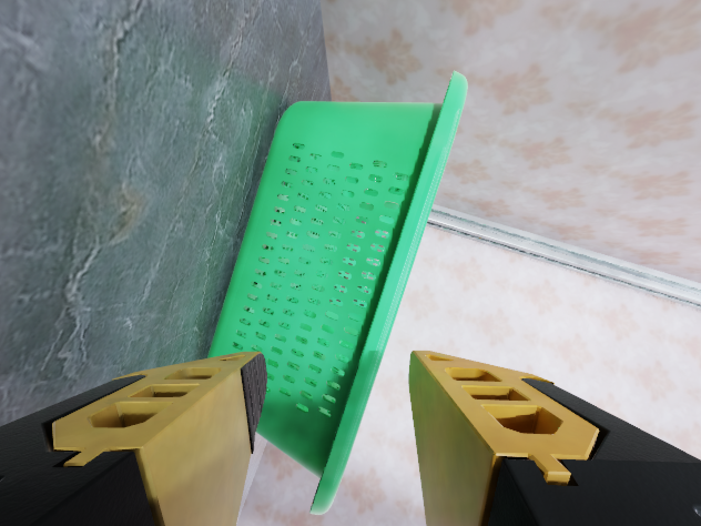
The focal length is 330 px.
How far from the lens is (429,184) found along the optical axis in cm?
14.3

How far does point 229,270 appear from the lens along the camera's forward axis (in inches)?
7.69

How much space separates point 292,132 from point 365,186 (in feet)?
0.180

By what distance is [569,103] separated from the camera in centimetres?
30.0

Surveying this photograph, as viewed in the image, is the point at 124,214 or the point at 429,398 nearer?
the point at 429,398

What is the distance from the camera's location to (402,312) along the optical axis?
53.3 cm

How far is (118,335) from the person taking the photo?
0.125 m

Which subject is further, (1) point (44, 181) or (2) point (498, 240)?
(2) point (498, 240)

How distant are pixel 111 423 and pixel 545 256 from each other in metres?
0.585

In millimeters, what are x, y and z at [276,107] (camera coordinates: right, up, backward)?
(-42, 90, -189)

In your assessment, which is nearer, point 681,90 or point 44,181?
point 44,181

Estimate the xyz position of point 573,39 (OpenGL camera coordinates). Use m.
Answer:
(0.170, 0.170, -0.249)

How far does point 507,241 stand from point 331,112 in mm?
433

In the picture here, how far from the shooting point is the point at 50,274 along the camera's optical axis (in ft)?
0.302

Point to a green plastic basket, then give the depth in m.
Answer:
(365,168), 0.168 m

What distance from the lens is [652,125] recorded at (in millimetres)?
293

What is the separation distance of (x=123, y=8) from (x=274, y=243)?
0.368 feet

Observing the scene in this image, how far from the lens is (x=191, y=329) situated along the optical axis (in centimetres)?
17.5
